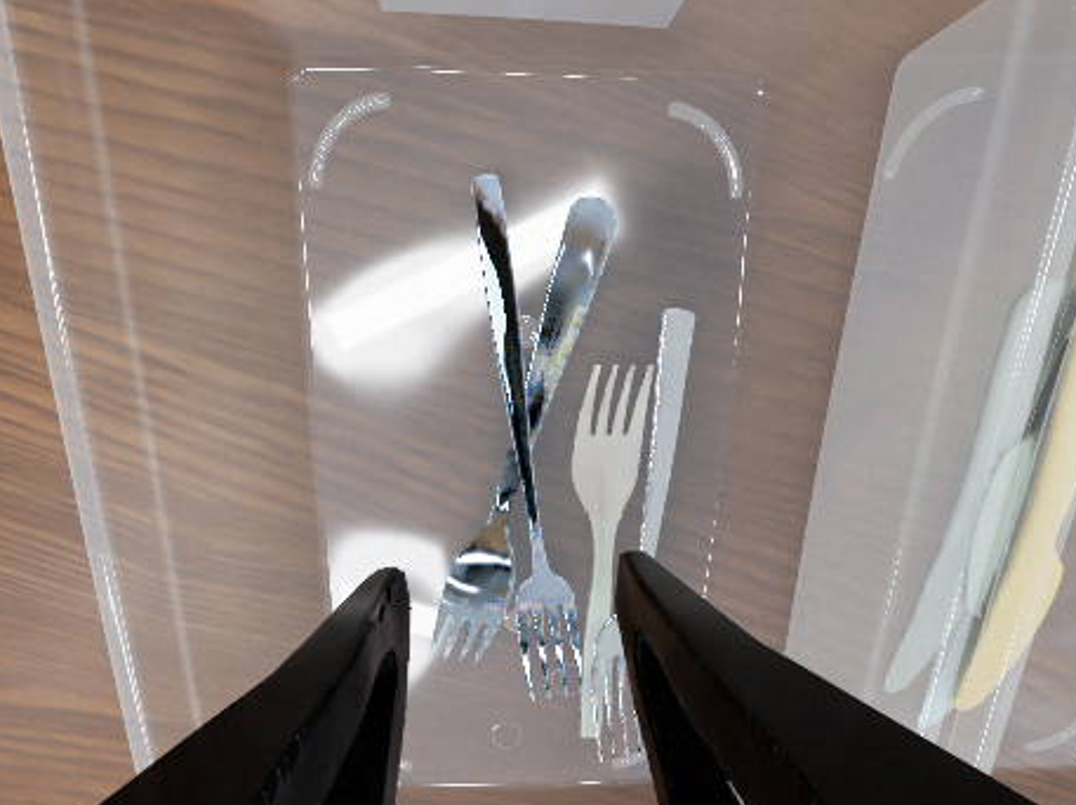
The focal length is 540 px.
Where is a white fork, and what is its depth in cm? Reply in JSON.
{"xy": [599, 467], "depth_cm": 20.7}
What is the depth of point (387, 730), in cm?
8.0
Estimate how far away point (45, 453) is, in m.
0.205
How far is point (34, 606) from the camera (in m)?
0.222
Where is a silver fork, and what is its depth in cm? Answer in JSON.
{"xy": [509, 316], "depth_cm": 18.4}
